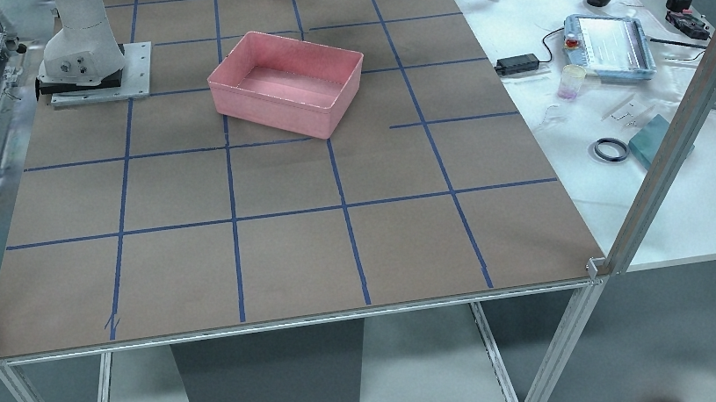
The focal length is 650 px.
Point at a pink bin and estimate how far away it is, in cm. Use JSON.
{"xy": [271, 88], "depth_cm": 169.8}
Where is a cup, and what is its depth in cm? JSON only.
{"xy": [574, 76], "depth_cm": 171.5}
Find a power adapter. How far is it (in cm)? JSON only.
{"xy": [522, 63], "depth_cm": 183.8}
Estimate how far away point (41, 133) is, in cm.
161.6
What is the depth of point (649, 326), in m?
2.140
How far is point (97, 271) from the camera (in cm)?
131.2
